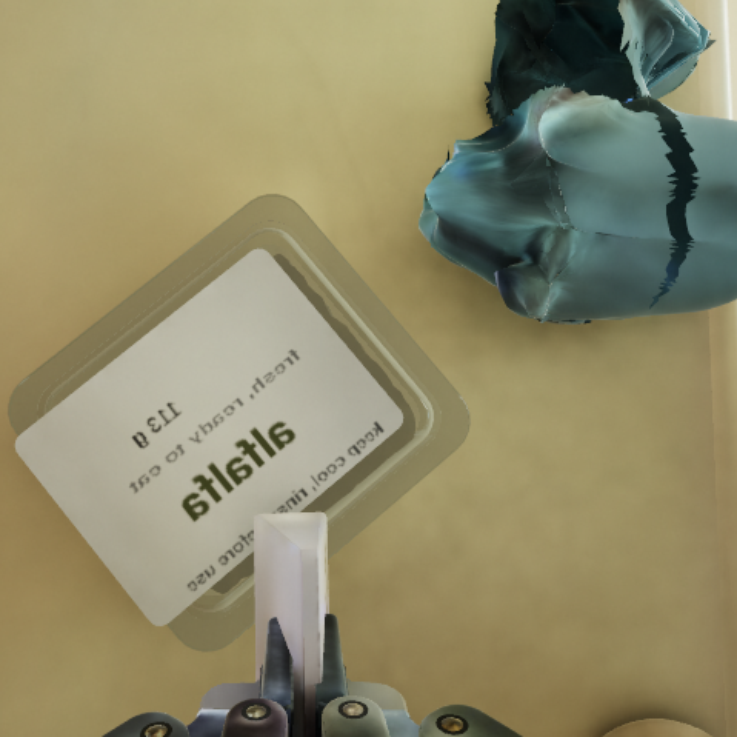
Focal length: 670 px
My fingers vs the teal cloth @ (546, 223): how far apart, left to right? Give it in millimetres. Right by 87 mm.
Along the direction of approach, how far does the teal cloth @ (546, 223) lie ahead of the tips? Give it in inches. Roughly 3.0 in.
